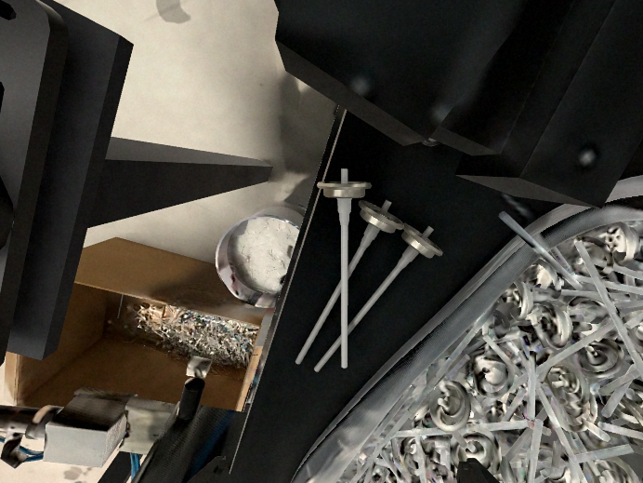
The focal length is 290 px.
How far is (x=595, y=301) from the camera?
182mm

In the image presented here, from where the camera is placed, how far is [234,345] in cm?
113.1

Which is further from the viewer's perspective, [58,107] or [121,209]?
[121,209]

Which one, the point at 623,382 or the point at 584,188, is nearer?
the point at 584,188

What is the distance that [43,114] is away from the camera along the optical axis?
154mm

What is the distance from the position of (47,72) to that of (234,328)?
1064mm

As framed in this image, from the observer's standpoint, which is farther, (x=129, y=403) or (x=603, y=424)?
(x=129, y=403)

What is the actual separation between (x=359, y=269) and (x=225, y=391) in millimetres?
1110

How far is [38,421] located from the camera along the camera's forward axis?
34.4cm

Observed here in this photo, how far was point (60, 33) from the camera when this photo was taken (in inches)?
5.81

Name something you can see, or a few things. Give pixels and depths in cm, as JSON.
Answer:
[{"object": "bucket", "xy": [237, 285], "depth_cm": 90.2}, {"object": "valve", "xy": [356, 191], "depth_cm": 16.4}]

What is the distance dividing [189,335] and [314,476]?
40.61 inches

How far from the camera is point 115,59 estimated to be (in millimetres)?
174

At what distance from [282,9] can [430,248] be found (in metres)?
0.148

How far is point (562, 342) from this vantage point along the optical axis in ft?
0.568

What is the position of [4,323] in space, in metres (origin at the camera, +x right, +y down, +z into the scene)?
(-0.172, 0.047, 0.180)

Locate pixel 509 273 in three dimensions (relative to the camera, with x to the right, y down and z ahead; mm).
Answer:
(120, 20, 166)

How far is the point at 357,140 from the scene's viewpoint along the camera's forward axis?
7.22 inches
